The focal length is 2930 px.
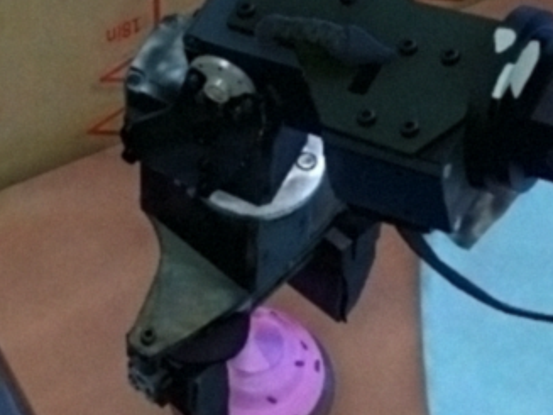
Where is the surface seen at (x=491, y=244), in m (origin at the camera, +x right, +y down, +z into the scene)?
(0.072, 0.013, 0.990)

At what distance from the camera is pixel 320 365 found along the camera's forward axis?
3.039 ft

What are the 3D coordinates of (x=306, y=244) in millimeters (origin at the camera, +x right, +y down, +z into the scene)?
(9, 11, 867)

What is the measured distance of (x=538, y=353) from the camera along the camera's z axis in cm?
96.8

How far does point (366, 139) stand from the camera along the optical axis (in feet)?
2.387

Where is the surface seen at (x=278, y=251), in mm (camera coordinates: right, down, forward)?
(0, 13, 852)

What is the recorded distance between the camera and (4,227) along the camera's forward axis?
3.261 feet

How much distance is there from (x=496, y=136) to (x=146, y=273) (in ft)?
0.906

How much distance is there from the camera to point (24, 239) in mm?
991

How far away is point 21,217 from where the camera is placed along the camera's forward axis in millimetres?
996

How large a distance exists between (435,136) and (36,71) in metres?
0.284

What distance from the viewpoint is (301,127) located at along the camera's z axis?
0.771 metres

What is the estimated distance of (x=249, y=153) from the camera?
0.798 meters

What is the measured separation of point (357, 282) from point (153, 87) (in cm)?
13.8

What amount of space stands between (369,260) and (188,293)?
0.076 m

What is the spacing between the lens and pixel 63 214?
39.26 inches
